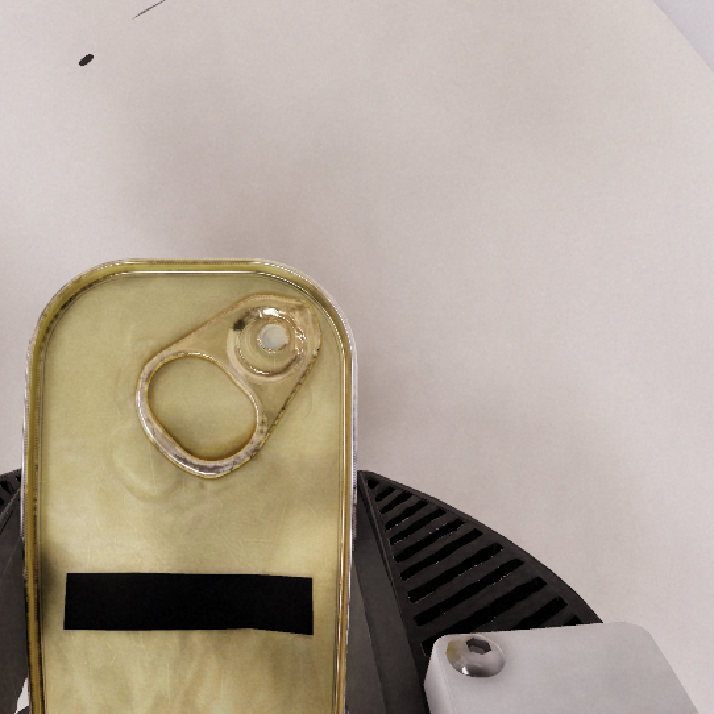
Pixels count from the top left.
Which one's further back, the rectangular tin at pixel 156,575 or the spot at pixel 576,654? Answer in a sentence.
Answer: That would be the rectangular tin at pixel 156,575.
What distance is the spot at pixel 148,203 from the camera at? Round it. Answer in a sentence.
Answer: It's 22cm away.
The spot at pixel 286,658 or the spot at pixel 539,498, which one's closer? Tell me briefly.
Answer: Closer: the spot at pixel 286,658
